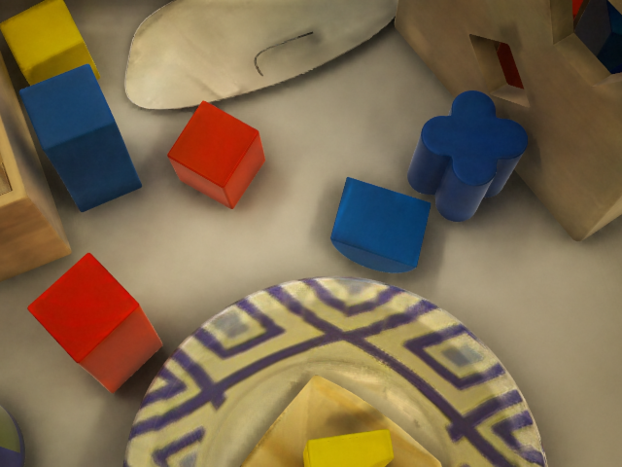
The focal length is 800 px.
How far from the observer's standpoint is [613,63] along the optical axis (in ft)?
1.160

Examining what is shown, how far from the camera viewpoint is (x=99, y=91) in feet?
1.016

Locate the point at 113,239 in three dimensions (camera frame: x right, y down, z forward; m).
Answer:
(-0.088, 0.003, 0.352)

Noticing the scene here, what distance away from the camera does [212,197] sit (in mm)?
356

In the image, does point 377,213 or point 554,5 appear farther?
point 377,213

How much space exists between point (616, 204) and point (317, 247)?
0.124m

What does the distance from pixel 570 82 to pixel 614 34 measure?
2.50 inches

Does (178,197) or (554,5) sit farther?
(178,197)

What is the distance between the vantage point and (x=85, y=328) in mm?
275

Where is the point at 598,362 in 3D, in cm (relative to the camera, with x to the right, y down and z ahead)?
(11.9, 5.3, 33.4)

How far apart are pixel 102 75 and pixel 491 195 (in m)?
0.192

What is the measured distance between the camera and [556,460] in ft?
1.047

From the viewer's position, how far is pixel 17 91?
0.379m

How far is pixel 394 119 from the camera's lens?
1.230 ft

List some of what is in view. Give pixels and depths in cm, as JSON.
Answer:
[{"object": "blue block", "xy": [77, 130], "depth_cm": 30.3}, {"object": "red block", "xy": [74, 320], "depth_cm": 27.6}]

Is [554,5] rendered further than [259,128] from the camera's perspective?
No

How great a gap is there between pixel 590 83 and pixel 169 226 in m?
0.183

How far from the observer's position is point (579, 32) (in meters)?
0.377
